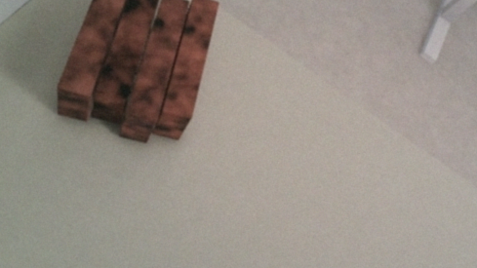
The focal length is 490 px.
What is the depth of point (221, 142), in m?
0.86
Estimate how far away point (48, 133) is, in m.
0.75
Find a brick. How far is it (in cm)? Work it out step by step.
Location: (150, 101)
Edges: (140, 64), (169, 73)
Span in pixels = sqrt((169 - 140)**2 + (73 - 64)**2) = 30 px
True span ~ 4.5 cm
Distance = focal length * true span / span in pixels = 490 * 4.5 / 30 = 73.5 cm
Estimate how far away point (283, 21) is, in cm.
200.3
